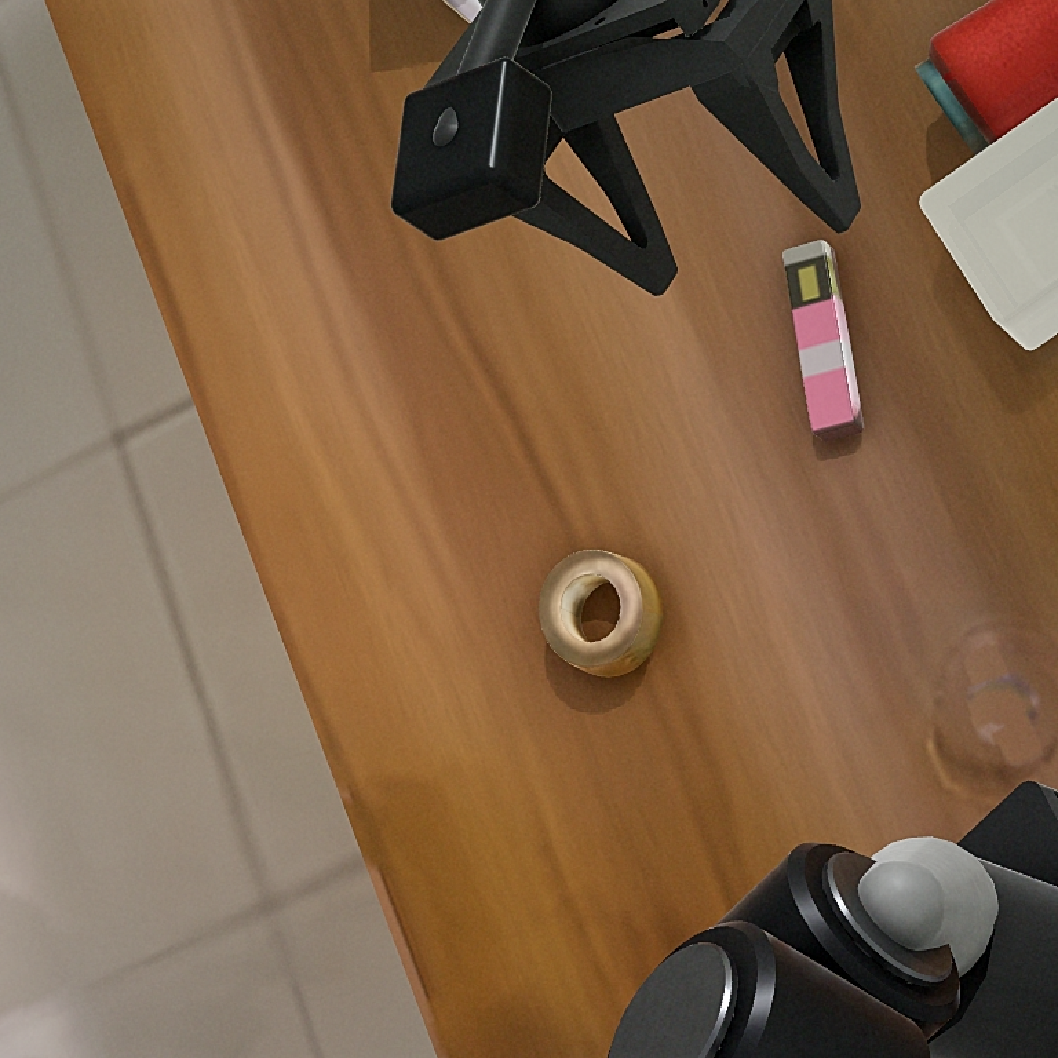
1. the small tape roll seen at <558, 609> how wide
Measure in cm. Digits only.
5
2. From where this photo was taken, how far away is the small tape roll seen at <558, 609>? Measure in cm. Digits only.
181
